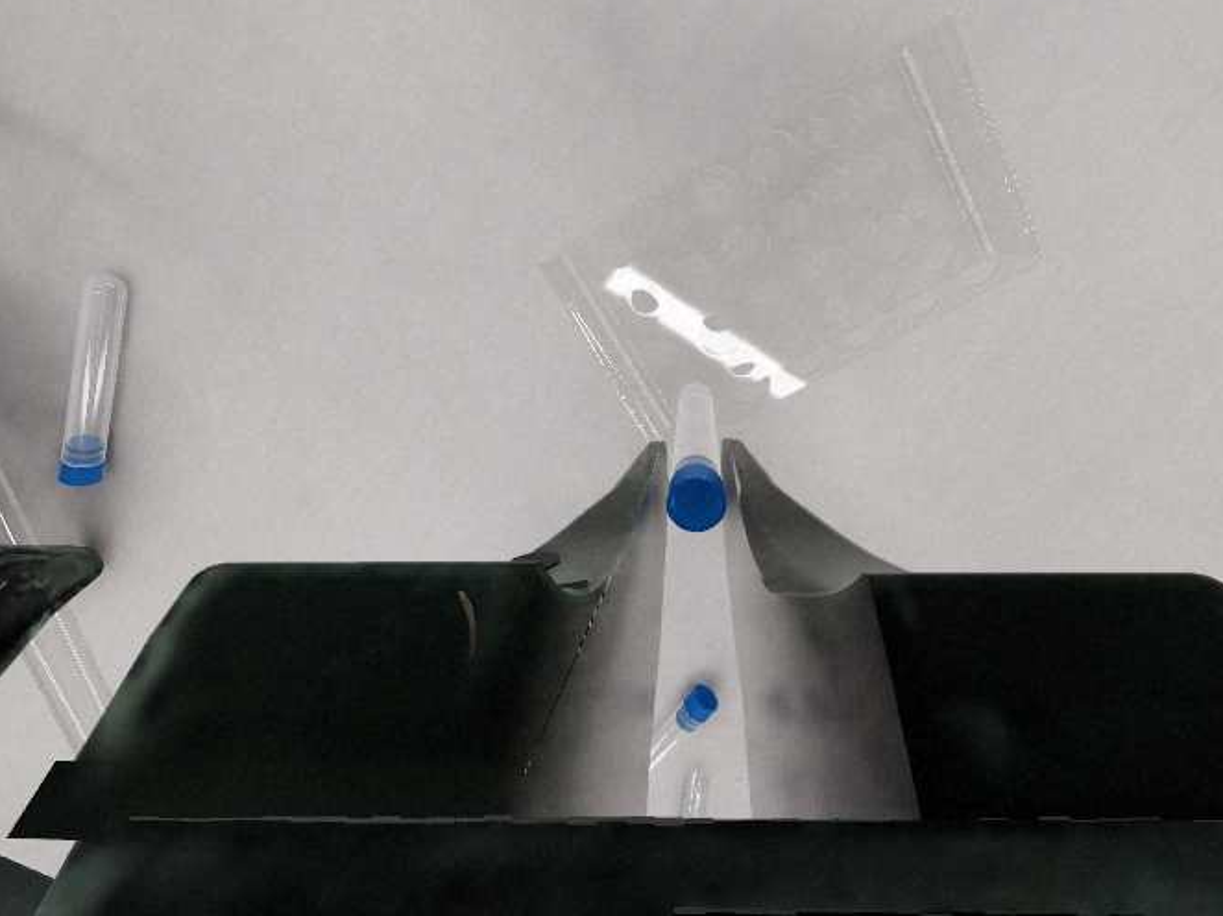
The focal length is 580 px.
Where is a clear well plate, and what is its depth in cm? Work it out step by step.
Position in the image: (774, 257)
Endpoints: (604, 375), (1003, 131)
Apparent size = sqrt((1003 - 604)^2 + (375 - 131)^2) = 468 px
True size ≈ 13.2 cm
Distance from the camera = focal length * true size / apparent size = 580 * 13.2 / 468 = 16.4 cm
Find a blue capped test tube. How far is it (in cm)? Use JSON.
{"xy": [699, 444], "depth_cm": 14.2}
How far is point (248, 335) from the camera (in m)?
0.217
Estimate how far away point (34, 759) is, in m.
0.279
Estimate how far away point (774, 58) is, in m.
0.186
